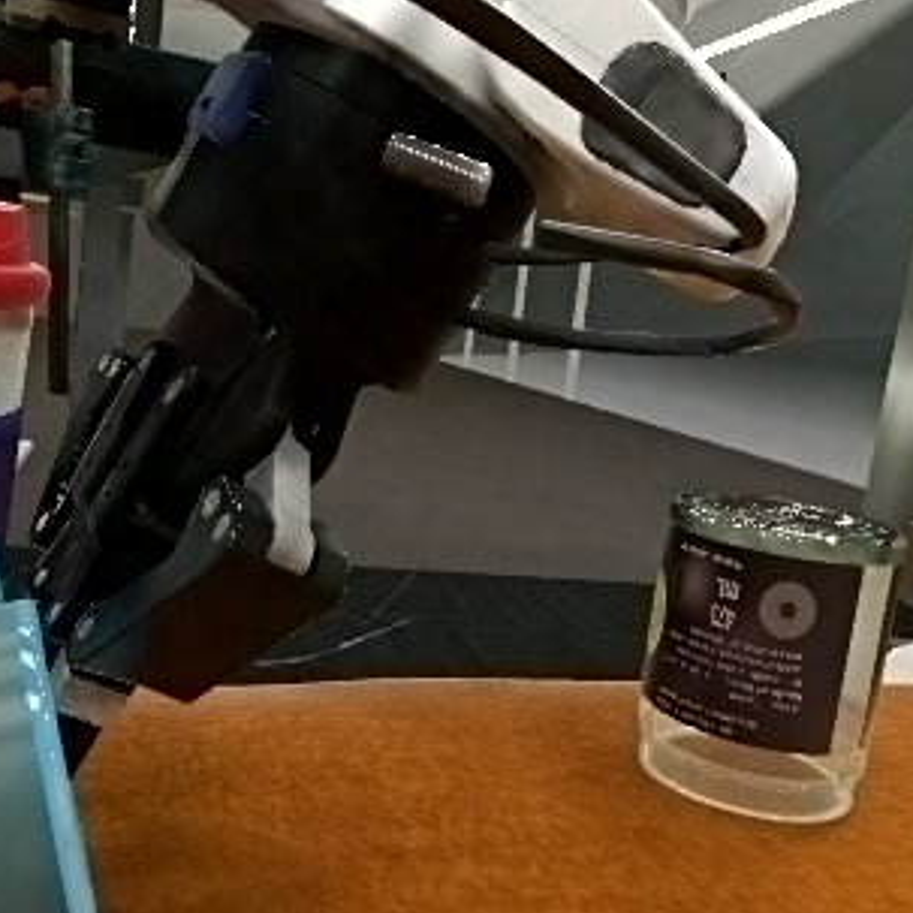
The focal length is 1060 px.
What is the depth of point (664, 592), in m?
0.393
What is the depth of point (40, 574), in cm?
25.6
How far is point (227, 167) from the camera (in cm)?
21.5
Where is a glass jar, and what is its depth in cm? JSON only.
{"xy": [763, 658], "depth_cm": 36.1}
